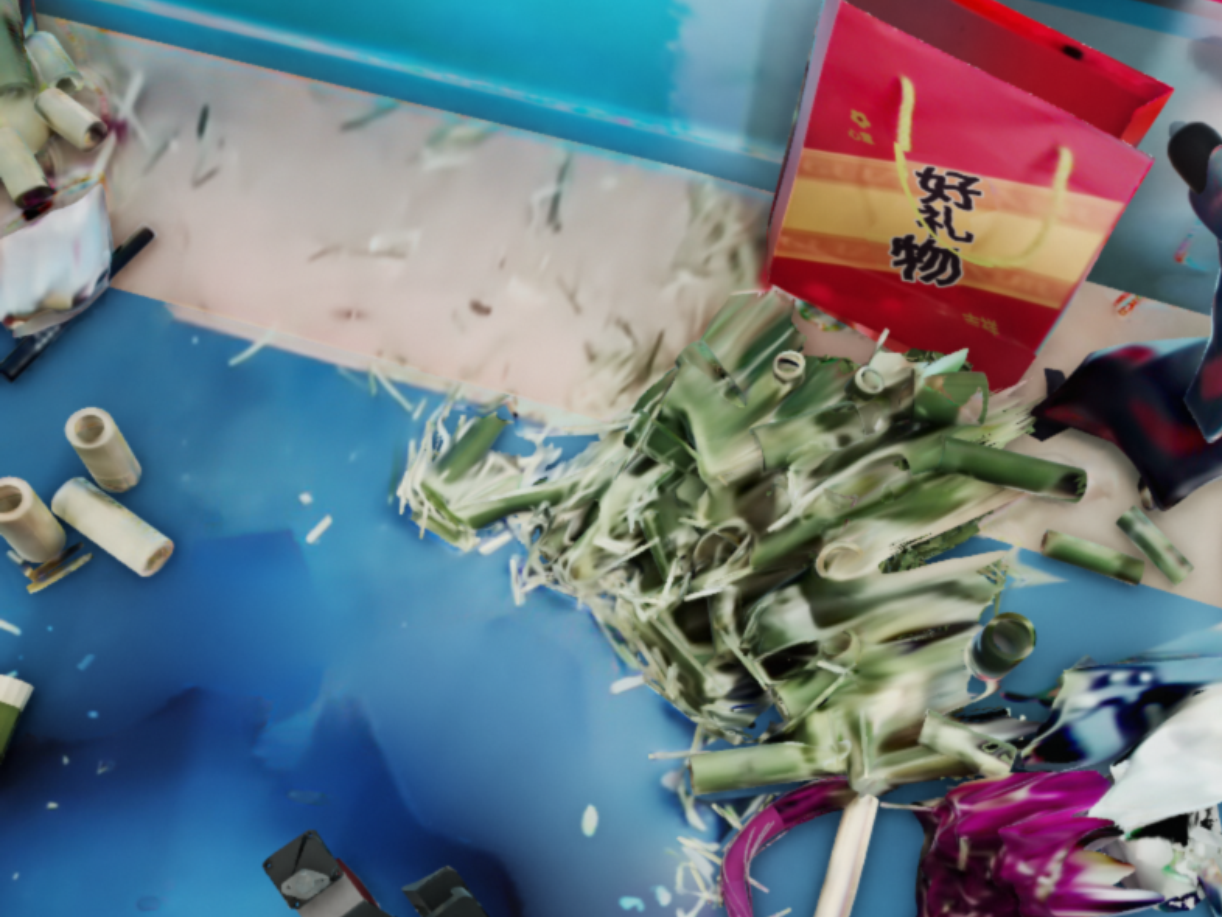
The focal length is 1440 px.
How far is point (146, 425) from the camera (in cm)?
89.4
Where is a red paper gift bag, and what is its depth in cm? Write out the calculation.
Position in the image: (952, 246)
Opposite edges: (796, 104), (1100, 252)
Size in the image = √((1100 - 796)² + (252 - 104)²) = 338 px
Actual size ≈ 21.0 cm
Distance = focal length · actual size / size in the image = 1440 · 21.0 / 338 = 89.5 cm
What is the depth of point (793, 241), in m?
0.961
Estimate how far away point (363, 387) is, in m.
0.926
